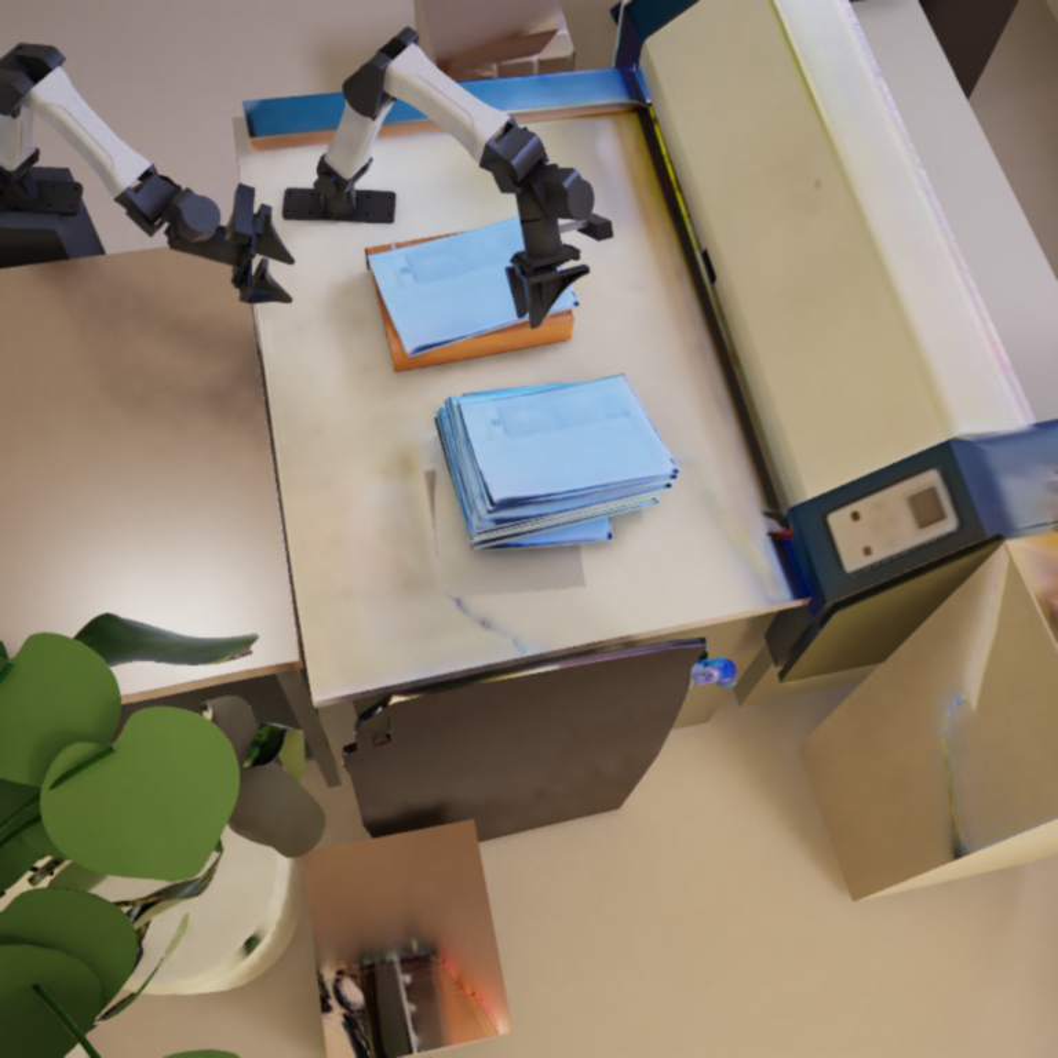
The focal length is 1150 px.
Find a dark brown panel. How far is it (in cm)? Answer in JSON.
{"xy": [518, 726], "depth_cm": 170.6}
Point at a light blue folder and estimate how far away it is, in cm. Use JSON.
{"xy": [537, 441], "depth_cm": 176.4}
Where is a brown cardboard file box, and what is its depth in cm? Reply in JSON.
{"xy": [455, 351], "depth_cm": 191.8}
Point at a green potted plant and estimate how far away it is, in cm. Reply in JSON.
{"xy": [170, 812], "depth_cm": 113.2}
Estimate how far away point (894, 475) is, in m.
1.719
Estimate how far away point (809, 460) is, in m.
1.819
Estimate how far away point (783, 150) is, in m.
1.971
